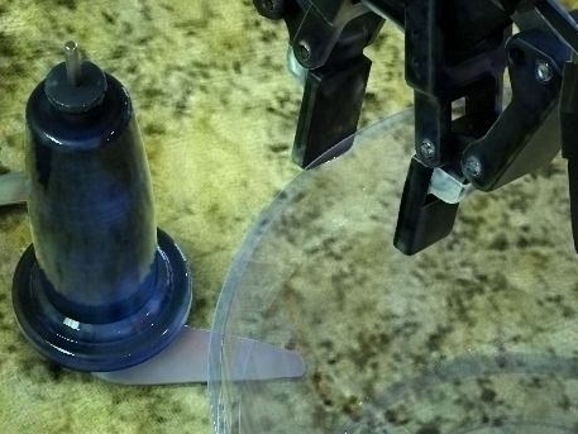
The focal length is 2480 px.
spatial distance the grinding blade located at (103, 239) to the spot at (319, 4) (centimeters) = 14.1
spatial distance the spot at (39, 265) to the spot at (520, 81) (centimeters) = 24.1
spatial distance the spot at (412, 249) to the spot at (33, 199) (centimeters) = 14.5
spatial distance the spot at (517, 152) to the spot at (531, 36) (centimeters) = 3.6
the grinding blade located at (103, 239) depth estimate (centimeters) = 83.3
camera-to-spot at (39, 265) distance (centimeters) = 86.6
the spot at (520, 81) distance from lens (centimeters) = 68.6
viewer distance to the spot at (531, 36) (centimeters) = 68.1
